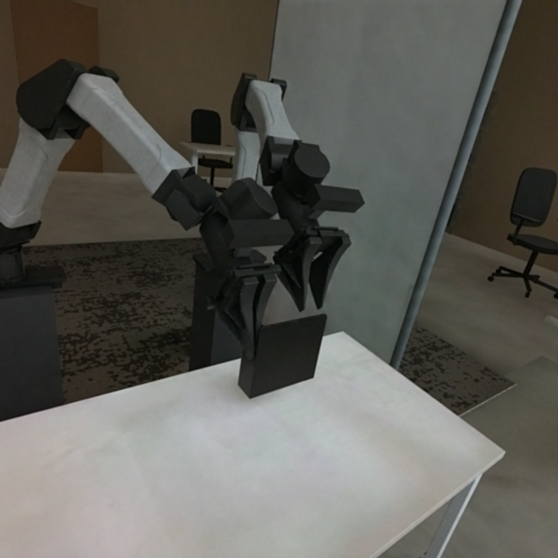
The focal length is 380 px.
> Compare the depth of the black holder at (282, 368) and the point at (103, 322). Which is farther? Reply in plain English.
It's the point at (103, 322).
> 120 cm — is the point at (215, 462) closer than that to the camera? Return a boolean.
True
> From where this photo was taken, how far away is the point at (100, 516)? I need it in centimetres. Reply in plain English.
Depth: 44.2 cm.
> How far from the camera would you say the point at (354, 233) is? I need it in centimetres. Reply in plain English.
That's 140.8 cm.
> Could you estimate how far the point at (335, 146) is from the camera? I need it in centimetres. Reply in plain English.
Estimated at 144.7 cm.
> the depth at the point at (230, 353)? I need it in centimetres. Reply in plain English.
Maybe 108.8 cm.
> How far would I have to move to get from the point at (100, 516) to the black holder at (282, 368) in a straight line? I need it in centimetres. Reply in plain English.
28.7 cm or so.
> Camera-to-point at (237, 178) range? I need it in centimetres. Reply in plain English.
88.9 cm or so.
